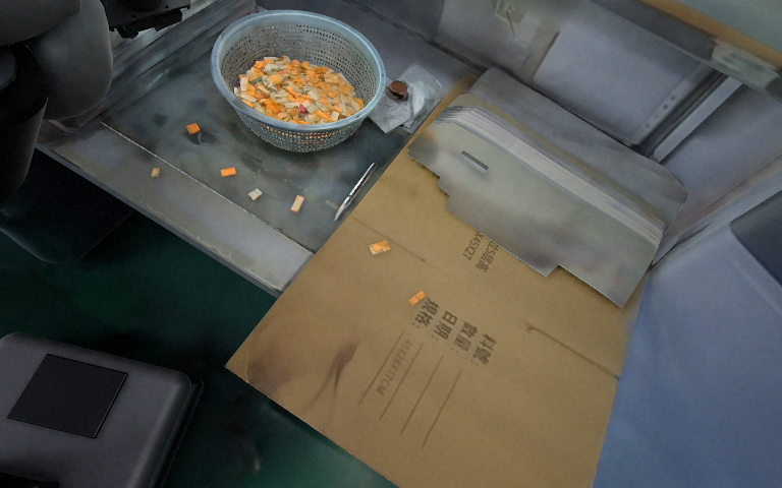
The span of the light blue plastic colander near (335,25) from edge to edge is 26.0 cm.
The brown cardboard sheet near (510,331) is at a depth of 60.7 cm.
